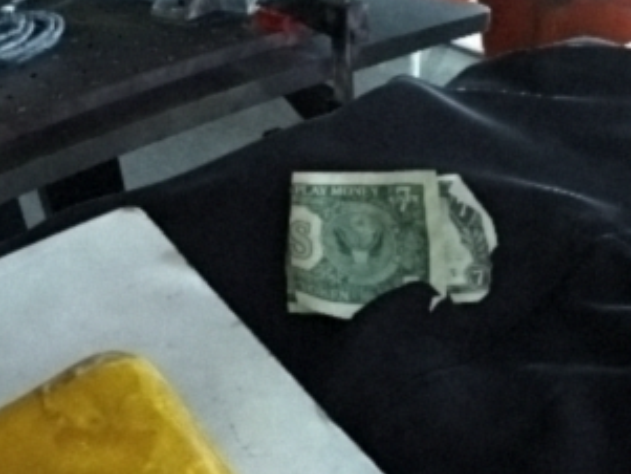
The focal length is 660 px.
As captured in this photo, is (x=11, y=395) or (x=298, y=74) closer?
(x=11, y=395)

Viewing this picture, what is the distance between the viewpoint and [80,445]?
0.389ft

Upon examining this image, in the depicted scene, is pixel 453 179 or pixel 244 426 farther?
pixel 453 179

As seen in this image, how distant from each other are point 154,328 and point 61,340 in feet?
0.115

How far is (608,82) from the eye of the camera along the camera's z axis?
39.9 centimetres

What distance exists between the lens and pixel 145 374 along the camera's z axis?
13.3cm

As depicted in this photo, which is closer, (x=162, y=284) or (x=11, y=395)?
(x=11, y=395)

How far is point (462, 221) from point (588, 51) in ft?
0.742

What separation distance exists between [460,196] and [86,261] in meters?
0.162

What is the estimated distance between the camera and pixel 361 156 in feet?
1.027

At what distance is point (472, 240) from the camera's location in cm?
27.7

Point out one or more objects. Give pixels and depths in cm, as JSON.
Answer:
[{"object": "green banknote", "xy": [384, 238], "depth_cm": 27.0}, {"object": "coiled grey cable", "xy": [11, 53], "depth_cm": 41.0}]

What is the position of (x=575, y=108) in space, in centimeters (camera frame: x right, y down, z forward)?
(15.9, -7.9, 37.9)

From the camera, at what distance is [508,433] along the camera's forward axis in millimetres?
188

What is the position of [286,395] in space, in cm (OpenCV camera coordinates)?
(-0.9, 4.9, 20.3)

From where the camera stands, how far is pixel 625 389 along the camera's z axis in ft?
0.622

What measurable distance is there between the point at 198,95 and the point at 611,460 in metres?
0.289

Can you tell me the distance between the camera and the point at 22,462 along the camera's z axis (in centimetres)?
11.5
